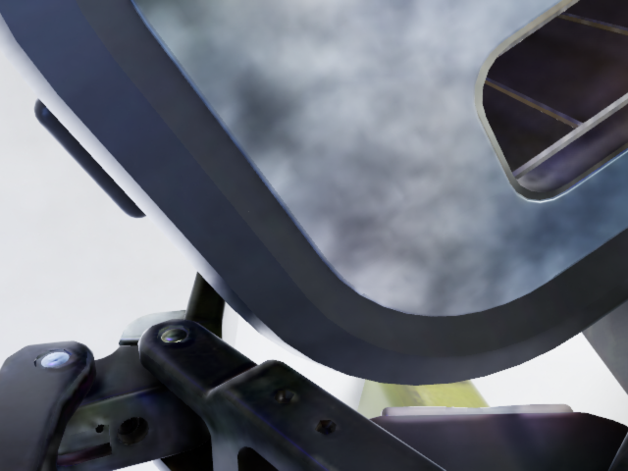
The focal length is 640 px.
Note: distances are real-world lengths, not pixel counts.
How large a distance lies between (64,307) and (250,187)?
0.240 m

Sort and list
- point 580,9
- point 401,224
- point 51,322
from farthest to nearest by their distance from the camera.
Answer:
1. point 51,322
2. point 580,9
3. point 401,224

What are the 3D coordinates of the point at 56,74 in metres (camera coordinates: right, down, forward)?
(-0.033, -0.020, 0.082)

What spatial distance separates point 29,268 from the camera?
11.43 inches

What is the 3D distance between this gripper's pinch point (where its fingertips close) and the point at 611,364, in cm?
5.8

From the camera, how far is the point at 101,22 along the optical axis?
0.257 ft

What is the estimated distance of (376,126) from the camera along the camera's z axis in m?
0.093

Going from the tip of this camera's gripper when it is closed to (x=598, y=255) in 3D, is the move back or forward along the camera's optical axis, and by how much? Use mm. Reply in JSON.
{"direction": "back", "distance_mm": 54}

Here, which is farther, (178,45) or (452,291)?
(452,291)

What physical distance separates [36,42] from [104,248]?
22.6cm

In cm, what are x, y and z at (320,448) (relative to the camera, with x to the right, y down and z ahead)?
(0.1, 2.7, 8.0)

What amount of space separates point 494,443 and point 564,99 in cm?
7.1

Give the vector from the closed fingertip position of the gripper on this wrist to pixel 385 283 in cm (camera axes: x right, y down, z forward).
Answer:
(-1.2, 0.2, -6.5)

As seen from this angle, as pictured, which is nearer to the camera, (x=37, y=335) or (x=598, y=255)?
(x=598, y=255)

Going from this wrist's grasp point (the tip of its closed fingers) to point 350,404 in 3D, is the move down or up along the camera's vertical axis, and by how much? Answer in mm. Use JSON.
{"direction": "down", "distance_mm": 95}

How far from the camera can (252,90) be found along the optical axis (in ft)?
0.281

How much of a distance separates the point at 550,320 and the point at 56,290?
0.242 m

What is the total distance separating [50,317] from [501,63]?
0.793 ft

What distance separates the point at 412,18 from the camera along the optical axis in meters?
0.087

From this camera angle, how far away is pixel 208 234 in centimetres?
9.7

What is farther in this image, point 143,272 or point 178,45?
point 143,272

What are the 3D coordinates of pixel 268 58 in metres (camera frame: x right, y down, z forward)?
(-0.006, -0.023, 0.084)

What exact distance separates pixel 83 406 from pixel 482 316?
70mm

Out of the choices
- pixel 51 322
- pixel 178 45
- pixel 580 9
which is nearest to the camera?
pixel 178 45

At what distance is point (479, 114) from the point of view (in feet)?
0.317

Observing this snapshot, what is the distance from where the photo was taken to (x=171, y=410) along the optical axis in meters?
0.110

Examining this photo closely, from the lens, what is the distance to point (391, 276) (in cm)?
10.5
